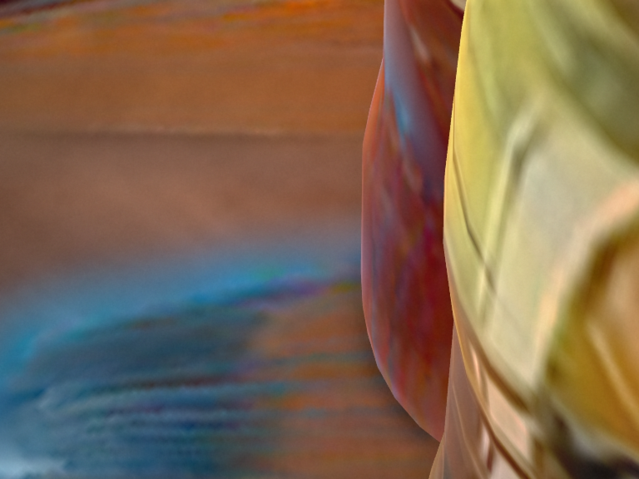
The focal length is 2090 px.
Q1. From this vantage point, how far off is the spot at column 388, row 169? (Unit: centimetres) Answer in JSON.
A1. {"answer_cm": 32.9}

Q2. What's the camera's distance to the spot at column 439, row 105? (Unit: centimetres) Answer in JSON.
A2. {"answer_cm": 30.1}

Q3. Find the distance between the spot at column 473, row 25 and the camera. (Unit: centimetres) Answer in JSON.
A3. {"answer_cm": 20.6}

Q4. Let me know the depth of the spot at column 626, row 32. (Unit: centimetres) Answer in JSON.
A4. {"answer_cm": 18.4}

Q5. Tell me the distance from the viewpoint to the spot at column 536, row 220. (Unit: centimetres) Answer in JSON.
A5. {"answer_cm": 19.9}

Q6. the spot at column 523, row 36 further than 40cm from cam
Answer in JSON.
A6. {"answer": false}

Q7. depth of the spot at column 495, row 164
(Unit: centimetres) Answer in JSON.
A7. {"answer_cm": 20.4}

